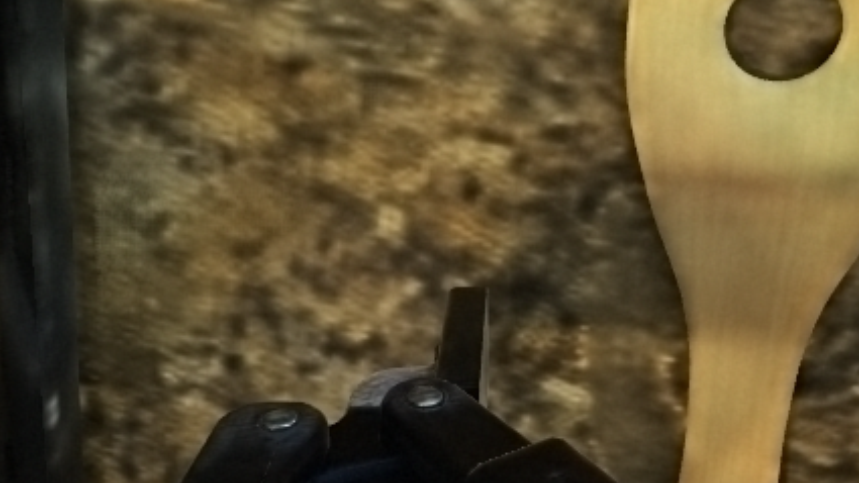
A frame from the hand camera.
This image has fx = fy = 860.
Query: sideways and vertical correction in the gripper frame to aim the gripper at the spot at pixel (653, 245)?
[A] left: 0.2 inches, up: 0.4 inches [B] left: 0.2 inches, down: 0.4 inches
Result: A
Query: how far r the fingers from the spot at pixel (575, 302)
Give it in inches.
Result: 0.9 inches
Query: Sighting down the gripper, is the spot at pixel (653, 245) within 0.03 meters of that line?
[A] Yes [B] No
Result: A
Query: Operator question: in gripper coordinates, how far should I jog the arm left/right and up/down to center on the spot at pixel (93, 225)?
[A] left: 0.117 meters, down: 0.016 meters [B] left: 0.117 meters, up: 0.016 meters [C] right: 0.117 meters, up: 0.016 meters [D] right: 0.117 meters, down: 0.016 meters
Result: B
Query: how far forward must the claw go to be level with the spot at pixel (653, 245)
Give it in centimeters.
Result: 0.6 centimeters
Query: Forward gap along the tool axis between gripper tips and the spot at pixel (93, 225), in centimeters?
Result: 0.6 centimeters
